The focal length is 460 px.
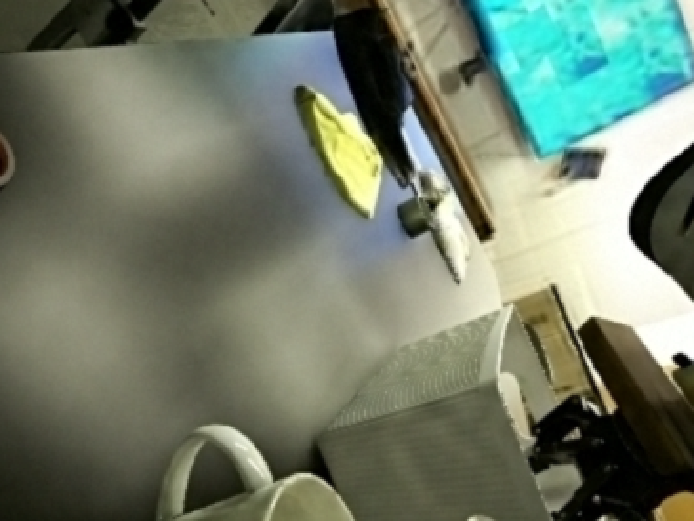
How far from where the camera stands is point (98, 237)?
28.8 centimetres

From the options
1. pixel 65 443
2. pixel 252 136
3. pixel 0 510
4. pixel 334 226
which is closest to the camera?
pixel 0 510

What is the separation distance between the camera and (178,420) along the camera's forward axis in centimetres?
28.4

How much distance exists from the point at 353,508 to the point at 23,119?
0.403 metres

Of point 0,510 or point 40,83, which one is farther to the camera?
point 40,83

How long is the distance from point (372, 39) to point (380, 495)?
4.034 ft

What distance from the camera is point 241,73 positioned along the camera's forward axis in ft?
2.070

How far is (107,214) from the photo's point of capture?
305 mm

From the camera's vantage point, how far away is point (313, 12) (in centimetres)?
140.9

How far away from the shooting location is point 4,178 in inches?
8.46

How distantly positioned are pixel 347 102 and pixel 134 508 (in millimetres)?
1030

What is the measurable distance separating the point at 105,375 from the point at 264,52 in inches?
24.99

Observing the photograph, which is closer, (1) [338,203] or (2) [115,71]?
(2) [115,71]

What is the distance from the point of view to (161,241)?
344 mm

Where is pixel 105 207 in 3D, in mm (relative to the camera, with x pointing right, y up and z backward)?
(-173, 39, -306)

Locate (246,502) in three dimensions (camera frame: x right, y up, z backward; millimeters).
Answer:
(-44, -104, -186)

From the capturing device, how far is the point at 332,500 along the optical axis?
0.719 feet

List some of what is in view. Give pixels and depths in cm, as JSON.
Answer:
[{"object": "yellow cloth", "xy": [332, 144], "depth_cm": 79.8}, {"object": "large tape roll", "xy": [416, 218], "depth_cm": 108.5}]
